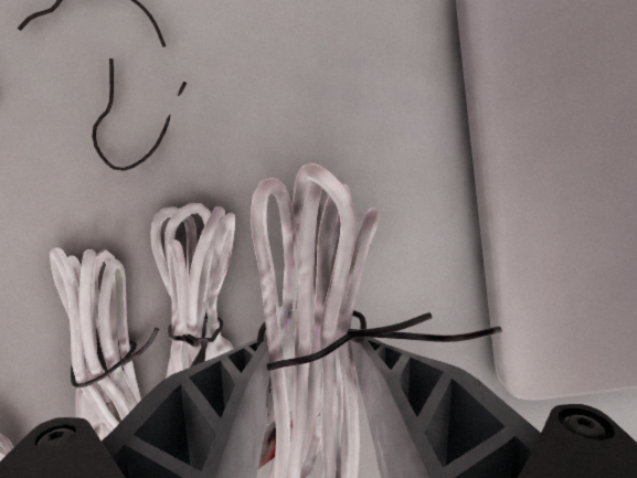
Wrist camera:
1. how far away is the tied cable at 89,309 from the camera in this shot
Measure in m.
0.134m
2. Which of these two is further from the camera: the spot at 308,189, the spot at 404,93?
the spot at 404,93
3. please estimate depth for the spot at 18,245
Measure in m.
0.149m
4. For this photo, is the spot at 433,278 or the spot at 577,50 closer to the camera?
the spot at 577,50
